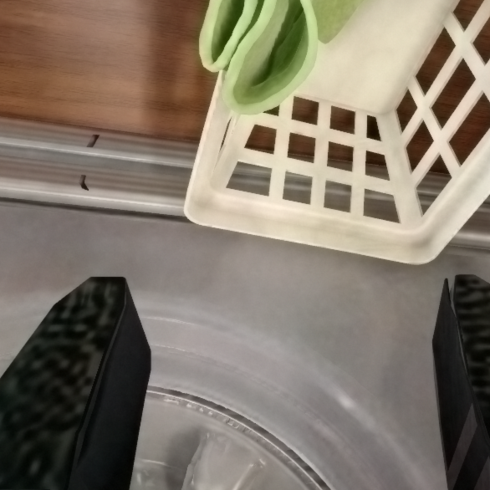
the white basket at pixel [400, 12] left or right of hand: right
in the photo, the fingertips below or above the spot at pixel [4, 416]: above
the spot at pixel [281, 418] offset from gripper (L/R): left 1 cm
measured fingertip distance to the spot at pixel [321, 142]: 13 cm
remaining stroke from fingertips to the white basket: 14 cm
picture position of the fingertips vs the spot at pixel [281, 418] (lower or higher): higher
